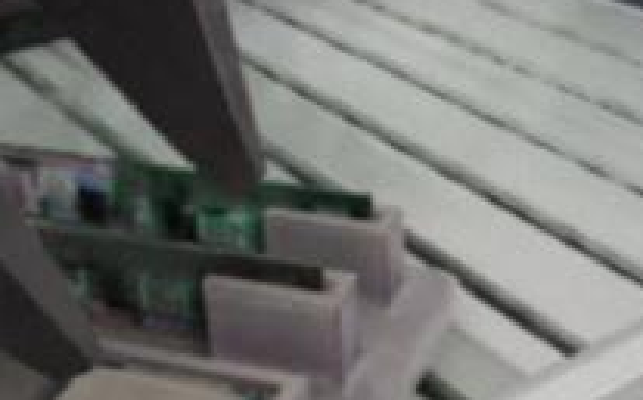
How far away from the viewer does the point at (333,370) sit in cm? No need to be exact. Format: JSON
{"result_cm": 28}

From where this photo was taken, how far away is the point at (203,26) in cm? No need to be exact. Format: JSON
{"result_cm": 24}

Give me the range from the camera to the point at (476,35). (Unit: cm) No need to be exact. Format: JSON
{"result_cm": 51}

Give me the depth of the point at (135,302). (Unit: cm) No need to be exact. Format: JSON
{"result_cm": 31}

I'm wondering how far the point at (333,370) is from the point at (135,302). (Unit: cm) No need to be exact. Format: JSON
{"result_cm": 6}

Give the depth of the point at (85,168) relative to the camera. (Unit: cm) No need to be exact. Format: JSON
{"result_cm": 34}

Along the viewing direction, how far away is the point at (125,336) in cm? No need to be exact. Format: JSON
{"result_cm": 31}

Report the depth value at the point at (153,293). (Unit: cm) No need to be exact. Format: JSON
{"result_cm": 30}

